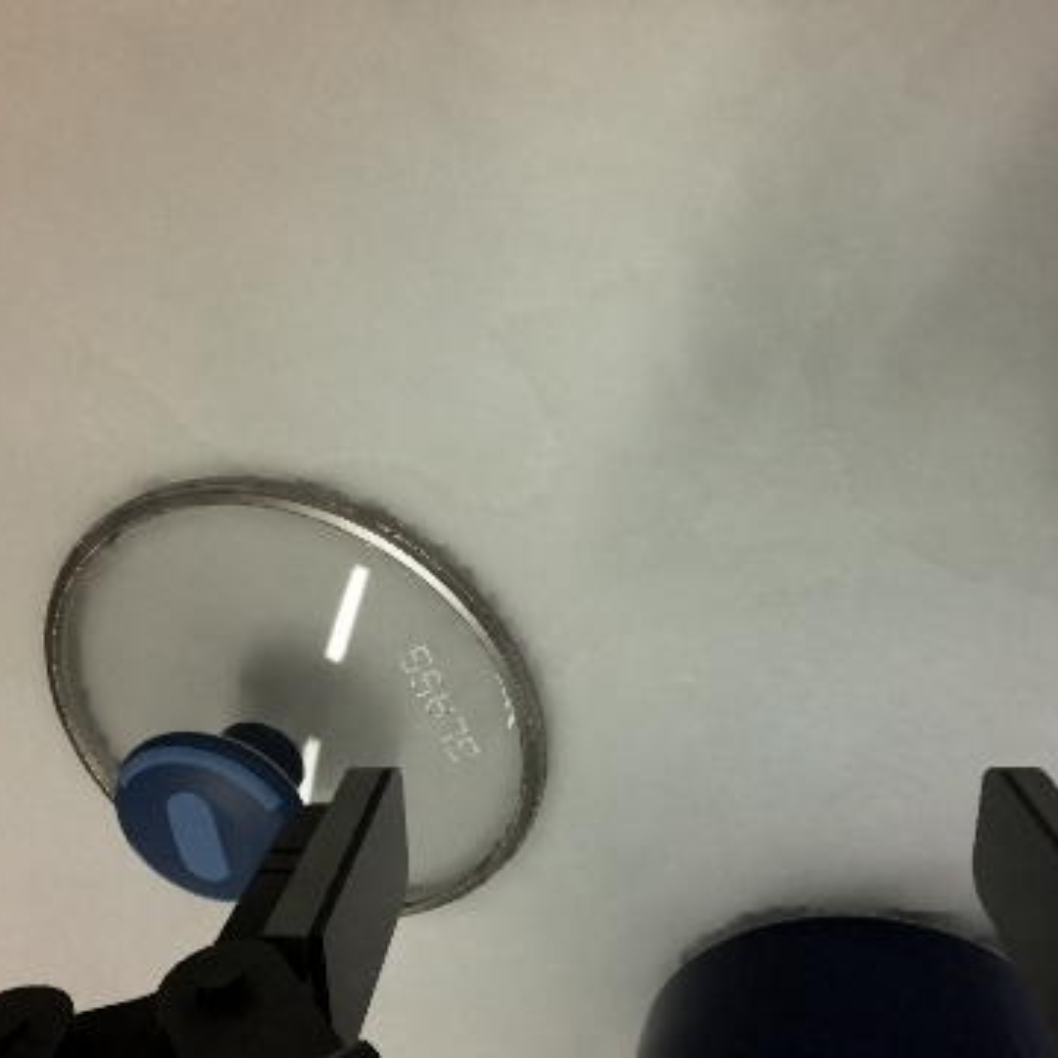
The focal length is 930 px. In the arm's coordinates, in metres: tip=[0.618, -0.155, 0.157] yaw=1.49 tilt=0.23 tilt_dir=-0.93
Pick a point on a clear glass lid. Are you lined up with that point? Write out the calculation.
Clear glass lid: pixel (260, 598)
Spot straight below the gripper: (732, 500)
Error right in the image ≈ -0.134 m
Error up in the image ≈ -0.034 m
Image right, in the arm's axes = (cos(yaw), sin(yaw)) = (cos(1.49), sin(1.49)) = (0.081, 0.997)
Image up, in the arm's axes = (-sin(yaw), cos(yaw)) = (-0.997, 0.081)
Move = error right * image right + error up * image up = -0.134 * (0.081, 0.997) + (-0.034) * (-0.997, 0.081) = (0.023, -0.136) m
New position = tip + move = (0.618, -0.155) + (0.023, -0.136) = (0.641, -0.291) m
Distance to move = sqrt(0.023^2 + (-0.136)^2) = 0.138 m
Lined up (within 0.02 m)? 0.138 >= 0.02, so no
